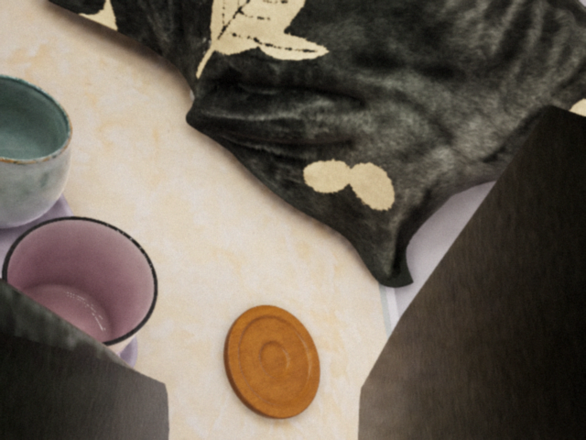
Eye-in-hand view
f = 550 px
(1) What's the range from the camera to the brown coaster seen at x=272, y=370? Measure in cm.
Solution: around 53.3 cm
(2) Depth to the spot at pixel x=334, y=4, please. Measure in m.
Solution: around 0.490 m
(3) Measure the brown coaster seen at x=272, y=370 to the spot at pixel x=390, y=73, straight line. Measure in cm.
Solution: around 30.0 cm
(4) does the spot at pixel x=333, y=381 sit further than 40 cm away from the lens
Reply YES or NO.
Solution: YES
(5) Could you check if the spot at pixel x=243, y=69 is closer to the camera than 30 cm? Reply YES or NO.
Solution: NO
